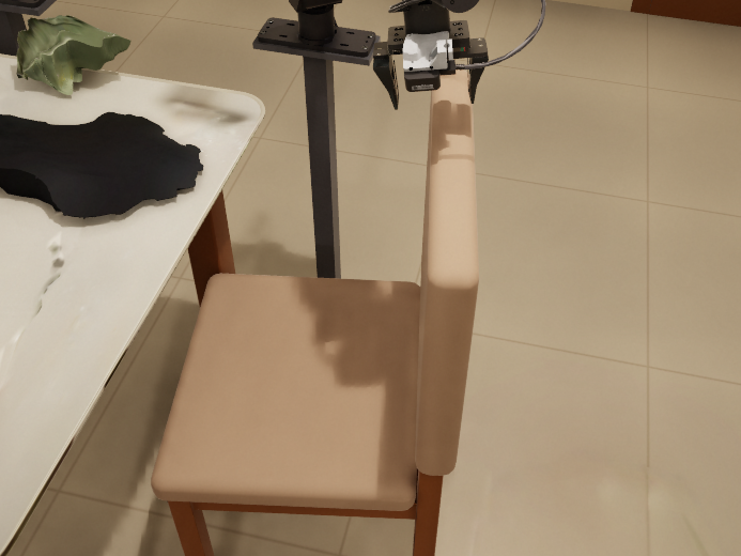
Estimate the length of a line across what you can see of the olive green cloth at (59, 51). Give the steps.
Actual size ≈ 15.4 cm
Endpoints: (18, 37), (102, 67)
Size in pixels = √((102 − 18)² + (67 − 37)²) = 89 px
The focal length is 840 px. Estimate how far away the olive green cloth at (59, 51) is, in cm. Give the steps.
Distance from the camera = focal length × actual size ÷ size in pixels = 840 × 15.4 ÷ 89 = 145.3 cm
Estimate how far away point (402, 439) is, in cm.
130.3
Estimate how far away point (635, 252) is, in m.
2.296
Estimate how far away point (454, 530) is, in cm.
168.6
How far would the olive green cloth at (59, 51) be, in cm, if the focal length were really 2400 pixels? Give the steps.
Distance from the camera = focal length × actual size ÷ size in pixels = 2400 × 15.4 ÷ 89 = 415.3 cm
